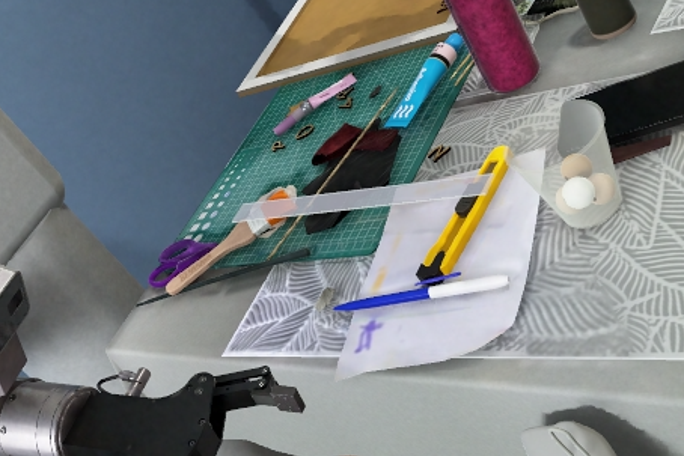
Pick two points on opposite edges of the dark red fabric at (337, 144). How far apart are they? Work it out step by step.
True span ≈ 5.8 cm
Edge pixels: (317, 165), (356, 126)
Span in the image = sqrt((356 - 317)^2 + (165 - 126)^2) = 55 px
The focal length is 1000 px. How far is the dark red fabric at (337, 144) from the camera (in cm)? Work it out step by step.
Depth = focal length * true span / span in the image = 1000 * 5.8 / 55 = 105.5 cm
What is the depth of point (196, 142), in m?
1.85
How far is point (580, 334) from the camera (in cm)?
68.2
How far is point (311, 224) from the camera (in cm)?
97.3
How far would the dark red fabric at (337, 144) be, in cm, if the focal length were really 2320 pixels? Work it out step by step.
Depth = focal length * true span / span in the image = 2320 * 5.8 / 55 = 244.7 cm
